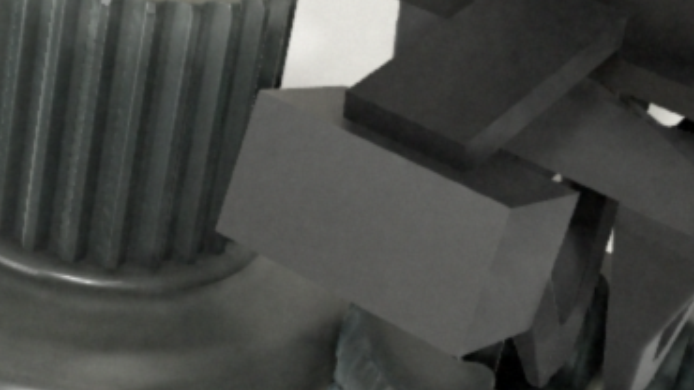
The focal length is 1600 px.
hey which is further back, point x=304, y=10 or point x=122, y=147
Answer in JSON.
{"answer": "point x=304, y=10"}

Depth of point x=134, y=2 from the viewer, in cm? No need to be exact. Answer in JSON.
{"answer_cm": 32}

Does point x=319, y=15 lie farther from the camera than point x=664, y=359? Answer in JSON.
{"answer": true}

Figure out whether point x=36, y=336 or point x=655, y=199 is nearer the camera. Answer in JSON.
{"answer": "point x=655, y=199"}

